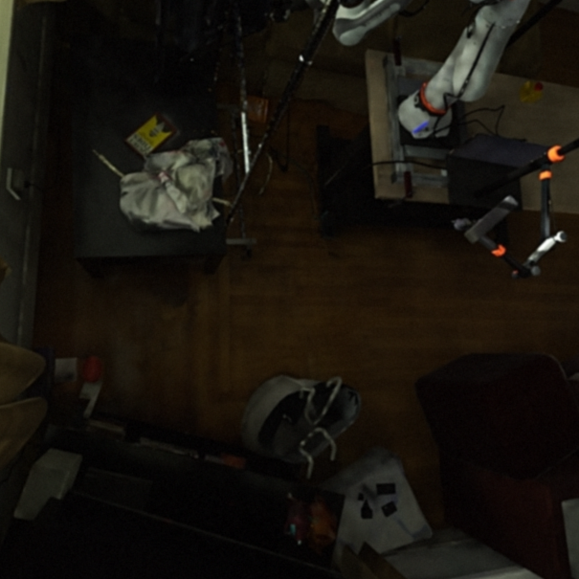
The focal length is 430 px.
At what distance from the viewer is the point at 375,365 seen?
2321 mm

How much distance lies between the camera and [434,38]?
2170mm

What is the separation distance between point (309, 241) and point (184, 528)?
57.55 inches

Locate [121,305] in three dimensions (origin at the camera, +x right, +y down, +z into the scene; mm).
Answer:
(-784, 76, 1992)

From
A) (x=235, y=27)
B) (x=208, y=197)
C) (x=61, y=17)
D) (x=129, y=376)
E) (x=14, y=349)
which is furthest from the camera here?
(x=61, y=17)

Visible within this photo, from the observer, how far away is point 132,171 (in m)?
1.646

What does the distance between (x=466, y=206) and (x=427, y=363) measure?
1.016m

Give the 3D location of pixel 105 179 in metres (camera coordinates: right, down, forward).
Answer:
(-0.697, -0.417, 1.613)

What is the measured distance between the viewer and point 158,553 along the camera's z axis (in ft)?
3.658

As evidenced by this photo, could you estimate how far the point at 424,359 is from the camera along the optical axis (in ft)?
7.913

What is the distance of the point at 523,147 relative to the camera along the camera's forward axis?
1621mm

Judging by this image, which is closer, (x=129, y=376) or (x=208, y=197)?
(x=208, y=197)

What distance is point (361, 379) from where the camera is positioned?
2.285 metres

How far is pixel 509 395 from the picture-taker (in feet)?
5.892

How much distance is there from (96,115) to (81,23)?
87.7 centimetres

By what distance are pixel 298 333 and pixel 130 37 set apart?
5.326 ft

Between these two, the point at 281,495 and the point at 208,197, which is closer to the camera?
the point at 281,495
